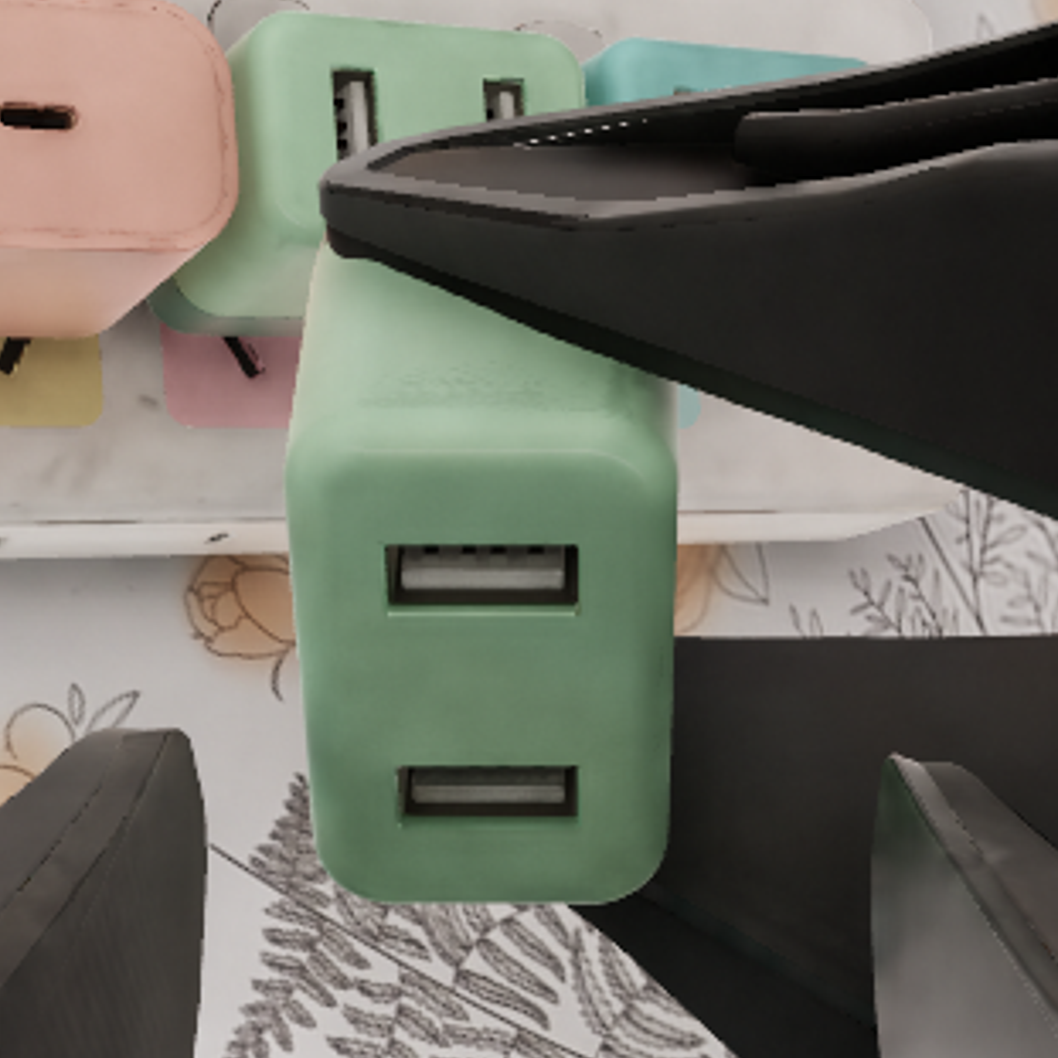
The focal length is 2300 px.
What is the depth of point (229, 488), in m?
0.29
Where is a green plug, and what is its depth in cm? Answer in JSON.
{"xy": [440, 682], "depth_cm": 15.5}
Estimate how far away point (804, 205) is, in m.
0.13
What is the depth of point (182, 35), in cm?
24.5
